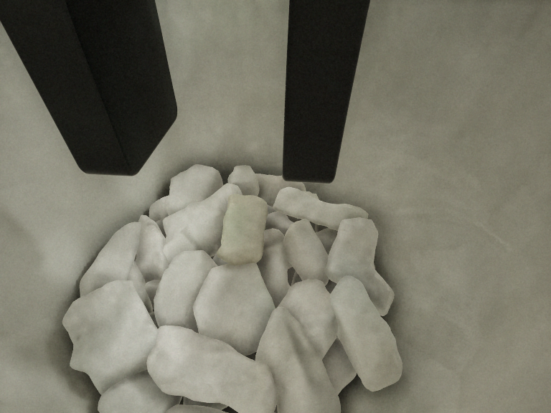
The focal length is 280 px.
is the camera less than 1.2 cm away from the spot at [315, 66]
Options: Yes | No
No
Estimate how far from the lens the spot at [83, 279] is.
Options: 3.6 cm | 16.7 cm | 36.1 cm | 7.7 cm
7.7 cm
Depth to the spot at [134, 183], please.
Options: 4.5 cm | 3.0 cm | 10.3 cm | 6.8 cm
10.3 cm
So how far away from us is the spot at [21, 72] in this picture?
Options: 6.6 cm | 1.9 cm | 3.6 cm
6.6 cm
Distance of the spot at [277, 230] from the lens?
Options: 12.2 cm | 8.3 cm
8.3 cm
Estimate the distance between the camera and the spot at [235, 214].
Options: 17.3 cm | 4.0 cm | 8.3 cm | 35.9 cm
8.3 cm
At what distance from the camera does the spot at [11, 178] appear?
Options: 3.7 cm | 6.7 cm
6.7 cm
